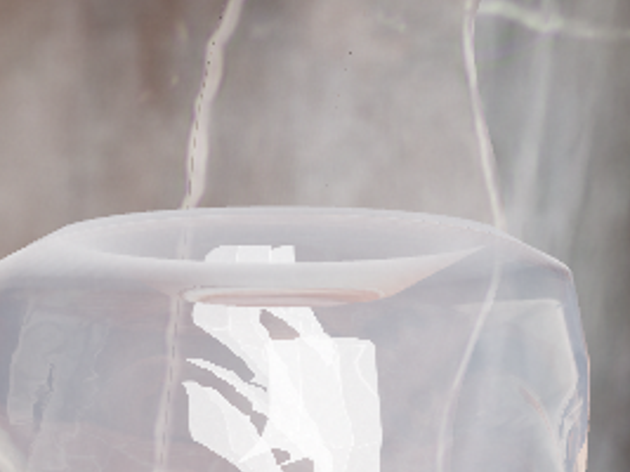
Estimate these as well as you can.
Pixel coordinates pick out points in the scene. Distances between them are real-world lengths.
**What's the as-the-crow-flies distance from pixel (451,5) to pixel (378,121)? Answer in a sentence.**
Going straight from pixel (451,5) to pixel (378,121) covers 2.2 in.

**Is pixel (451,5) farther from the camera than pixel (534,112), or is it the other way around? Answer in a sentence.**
Between pixel (534,112) and pixel (451,5), the one that lies farther from the camera is pixel (534,112).

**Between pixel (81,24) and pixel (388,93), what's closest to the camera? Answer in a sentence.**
Checking pixel (81,24) against pixel (388,93), the one with less depth is pixel (81,24).

